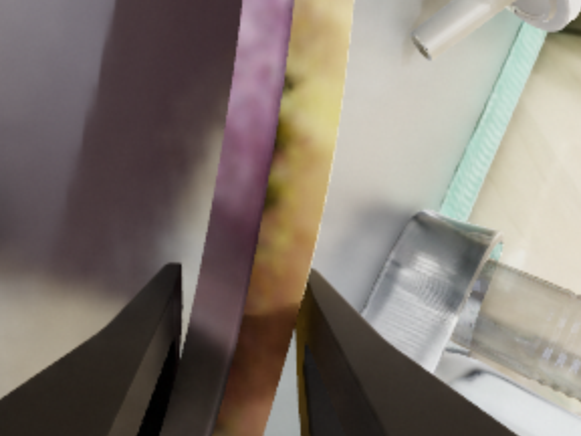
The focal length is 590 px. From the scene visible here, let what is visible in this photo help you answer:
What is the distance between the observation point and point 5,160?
104mm

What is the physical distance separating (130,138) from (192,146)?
0.088 ft

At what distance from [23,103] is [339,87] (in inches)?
2.25

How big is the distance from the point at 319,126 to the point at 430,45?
0.668 ft

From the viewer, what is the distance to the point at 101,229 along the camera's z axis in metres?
0.14

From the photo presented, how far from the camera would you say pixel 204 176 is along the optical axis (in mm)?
169

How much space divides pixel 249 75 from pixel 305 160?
0.68 inches

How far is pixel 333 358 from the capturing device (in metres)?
0.08

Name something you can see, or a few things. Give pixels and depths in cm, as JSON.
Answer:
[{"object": "mint-green strip", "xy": [493, 128], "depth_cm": 55.2}]

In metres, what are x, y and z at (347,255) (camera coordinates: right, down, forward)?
(0.029, 0.020, 0.330)

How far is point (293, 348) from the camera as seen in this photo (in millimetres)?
301

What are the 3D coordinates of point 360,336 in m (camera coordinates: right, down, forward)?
(0.009, 0.016, 0.085)

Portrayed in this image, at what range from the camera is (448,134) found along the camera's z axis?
0.46 metres

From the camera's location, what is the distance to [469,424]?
65 mm

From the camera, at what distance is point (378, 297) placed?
401 millimetres
